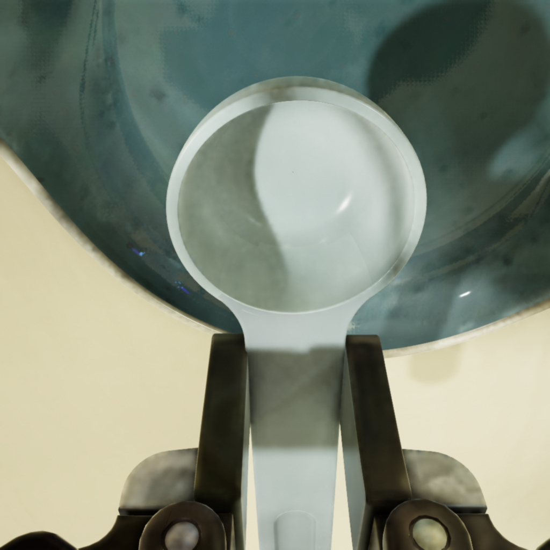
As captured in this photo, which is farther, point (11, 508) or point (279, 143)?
point (11, 508)

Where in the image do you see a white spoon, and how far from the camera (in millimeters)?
[318,173], 108 millimeters

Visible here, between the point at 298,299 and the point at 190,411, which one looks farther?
the point at 190,411

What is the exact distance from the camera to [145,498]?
87 millimetres

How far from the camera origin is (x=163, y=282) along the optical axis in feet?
0.58

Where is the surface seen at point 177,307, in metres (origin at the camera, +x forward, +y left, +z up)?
(0.176, 0.031, -0.010)

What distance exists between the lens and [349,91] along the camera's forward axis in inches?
3.31

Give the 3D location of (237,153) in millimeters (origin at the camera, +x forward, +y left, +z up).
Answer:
(105, 7, 23)

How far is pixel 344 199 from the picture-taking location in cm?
11.1

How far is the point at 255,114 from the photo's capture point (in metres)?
0.10

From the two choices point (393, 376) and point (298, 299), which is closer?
point (298, 299)

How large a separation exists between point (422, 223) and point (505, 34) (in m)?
0.09

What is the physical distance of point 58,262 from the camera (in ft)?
0.68

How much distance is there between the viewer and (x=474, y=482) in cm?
8.9

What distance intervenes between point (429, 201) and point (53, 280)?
0.14m

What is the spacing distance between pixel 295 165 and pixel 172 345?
0.470ft

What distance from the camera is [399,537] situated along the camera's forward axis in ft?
0.25

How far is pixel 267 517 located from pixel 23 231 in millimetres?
131
